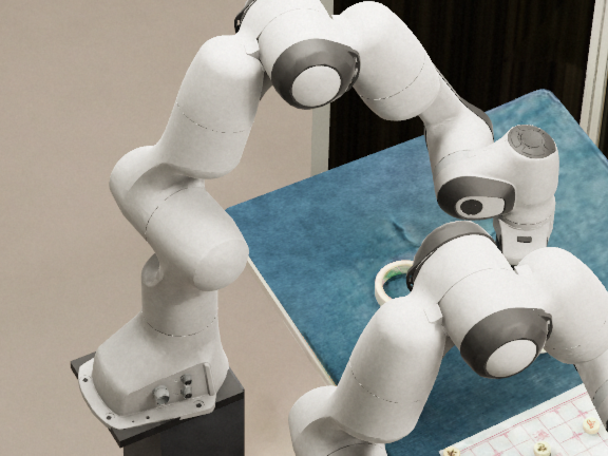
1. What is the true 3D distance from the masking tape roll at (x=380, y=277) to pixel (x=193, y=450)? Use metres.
About 0.39 m
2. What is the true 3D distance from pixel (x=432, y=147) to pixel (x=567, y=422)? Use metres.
About 0.46 m
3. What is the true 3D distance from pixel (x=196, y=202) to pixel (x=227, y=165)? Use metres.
About 0.09 m
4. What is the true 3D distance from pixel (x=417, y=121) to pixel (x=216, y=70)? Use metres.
About 1.34 m
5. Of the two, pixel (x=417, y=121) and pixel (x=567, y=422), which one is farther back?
Pixel (x=417, y=121)
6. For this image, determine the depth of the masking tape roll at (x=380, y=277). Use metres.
About 4.43 m
